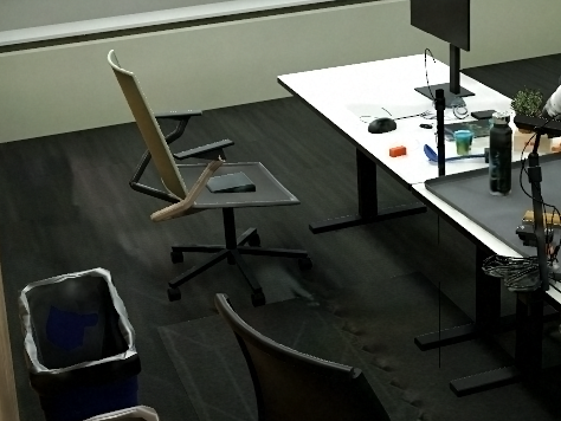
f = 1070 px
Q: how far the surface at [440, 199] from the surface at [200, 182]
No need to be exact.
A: About 113cm.
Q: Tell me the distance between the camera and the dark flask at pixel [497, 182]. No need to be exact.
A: About 345cm.
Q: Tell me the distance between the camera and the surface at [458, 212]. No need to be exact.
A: About 338cm.
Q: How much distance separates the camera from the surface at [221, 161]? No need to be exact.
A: About 423cm.
